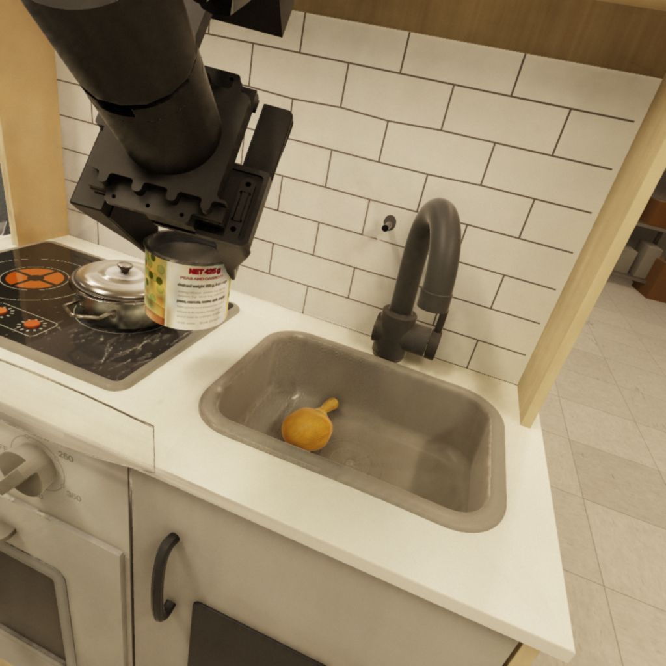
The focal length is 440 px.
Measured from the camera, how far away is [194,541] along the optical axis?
31.6 centimetres

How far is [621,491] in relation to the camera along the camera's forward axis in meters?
1.417

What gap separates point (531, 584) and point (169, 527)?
9.58 inches

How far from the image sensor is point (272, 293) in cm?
53.0

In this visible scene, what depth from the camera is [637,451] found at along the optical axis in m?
1.633

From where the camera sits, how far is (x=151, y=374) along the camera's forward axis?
369mm

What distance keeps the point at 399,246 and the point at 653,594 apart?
1.213 m

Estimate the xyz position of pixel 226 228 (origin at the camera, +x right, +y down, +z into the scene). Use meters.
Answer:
(-0.063, -0.062, 0.263)

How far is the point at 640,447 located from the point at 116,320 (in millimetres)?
1898

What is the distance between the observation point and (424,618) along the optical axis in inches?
10.63

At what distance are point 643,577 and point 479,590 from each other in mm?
1229

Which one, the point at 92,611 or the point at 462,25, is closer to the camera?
the point at 462,25

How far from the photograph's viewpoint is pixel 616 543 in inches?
48.02

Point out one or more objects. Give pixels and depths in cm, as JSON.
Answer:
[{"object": "stove knob", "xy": [26, 464], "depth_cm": 31.8}, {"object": "silver metal pot", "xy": [106, 315], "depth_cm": 38.3}, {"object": "tap lever", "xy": [429, 347], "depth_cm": 44.5}, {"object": "chicken leg", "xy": [298, 434], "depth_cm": 39.3}, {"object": "tap spout", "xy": [425, 230], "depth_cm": 39.4}, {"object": "silver pot lid", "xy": [111, 272], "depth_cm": 42.0}]

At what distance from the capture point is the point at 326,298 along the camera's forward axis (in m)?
0.510

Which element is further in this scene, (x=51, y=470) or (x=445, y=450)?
(x=445, y=450)

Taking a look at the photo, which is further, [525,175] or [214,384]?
[525,175]

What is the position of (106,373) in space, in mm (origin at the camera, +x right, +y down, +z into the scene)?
(-180, 32, 352)
